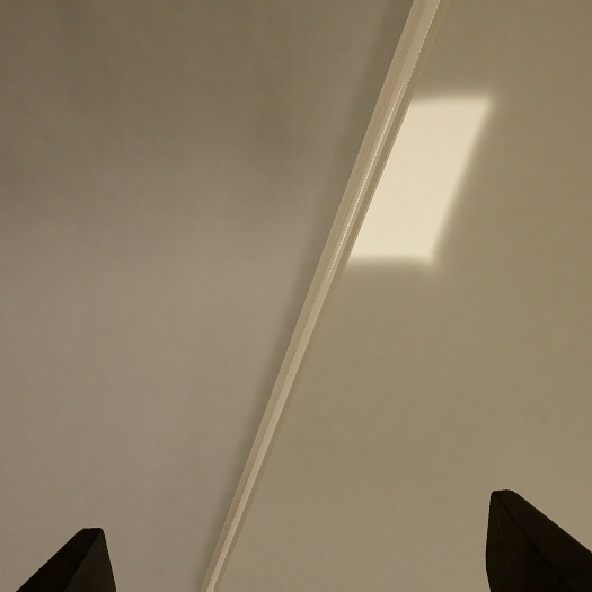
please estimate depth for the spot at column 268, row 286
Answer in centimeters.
17.6 centimetres
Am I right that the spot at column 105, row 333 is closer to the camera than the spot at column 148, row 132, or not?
no
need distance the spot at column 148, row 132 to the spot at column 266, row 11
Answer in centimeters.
3.2 centimetres
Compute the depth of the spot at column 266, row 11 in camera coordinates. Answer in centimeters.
13.2 centimetres
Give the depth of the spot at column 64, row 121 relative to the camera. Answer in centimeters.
14.5 centimetres
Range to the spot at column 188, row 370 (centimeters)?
19.5 centimetres
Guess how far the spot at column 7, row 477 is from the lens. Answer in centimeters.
22.3 centimetres
